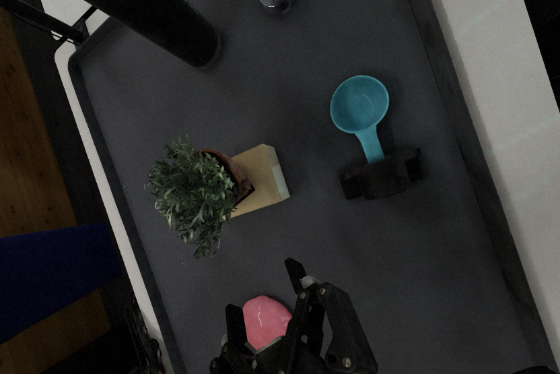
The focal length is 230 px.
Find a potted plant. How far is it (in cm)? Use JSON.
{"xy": [209, 197], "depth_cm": 24.0}
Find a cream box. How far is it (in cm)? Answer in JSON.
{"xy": [274, 184], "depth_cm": 33.5}
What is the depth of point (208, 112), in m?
0.42
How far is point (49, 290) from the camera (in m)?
1.28
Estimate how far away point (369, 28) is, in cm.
31.7
